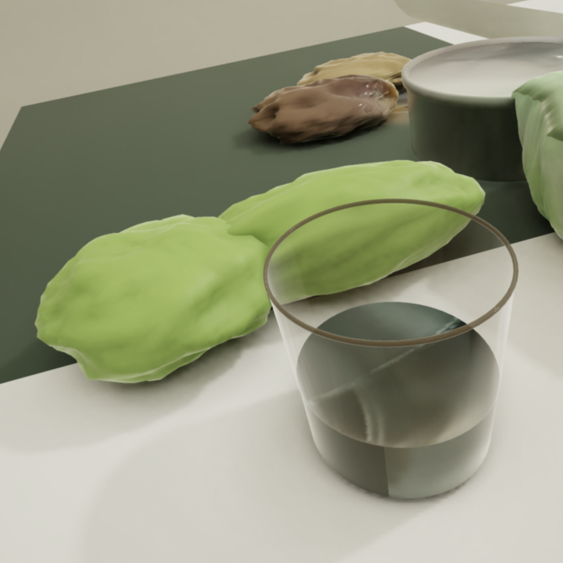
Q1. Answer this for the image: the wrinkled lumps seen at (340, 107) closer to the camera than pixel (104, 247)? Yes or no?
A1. No

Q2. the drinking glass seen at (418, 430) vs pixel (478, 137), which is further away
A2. Pixel (478, 137)

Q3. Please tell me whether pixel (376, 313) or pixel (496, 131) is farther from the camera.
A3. Pixel (496, 131)

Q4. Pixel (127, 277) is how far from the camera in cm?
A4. 24.5 cm

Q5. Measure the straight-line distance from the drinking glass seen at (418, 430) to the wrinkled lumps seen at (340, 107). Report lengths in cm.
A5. 37.4 cm

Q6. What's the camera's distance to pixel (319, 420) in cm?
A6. 20.0 cm

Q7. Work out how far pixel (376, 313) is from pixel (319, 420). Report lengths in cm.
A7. 6.2 cm

